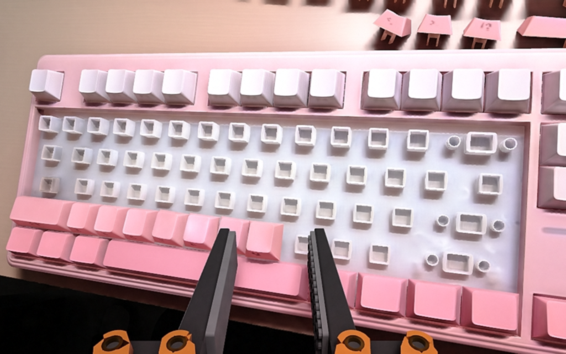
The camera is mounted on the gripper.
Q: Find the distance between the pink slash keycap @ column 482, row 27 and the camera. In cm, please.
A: 20.5 centimeters
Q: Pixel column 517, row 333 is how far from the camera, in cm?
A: 17.1 centimeters
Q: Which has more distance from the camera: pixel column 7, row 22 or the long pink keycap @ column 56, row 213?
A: Pixel column 7, row 22
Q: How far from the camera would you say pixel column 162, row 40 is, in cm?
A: 27.5 centimeters
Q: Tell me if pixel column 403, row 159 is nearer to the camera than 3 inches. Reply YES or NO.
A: NO
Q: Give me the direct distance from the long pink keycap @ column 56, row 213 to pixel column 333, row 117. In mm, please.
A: 171 millimeters
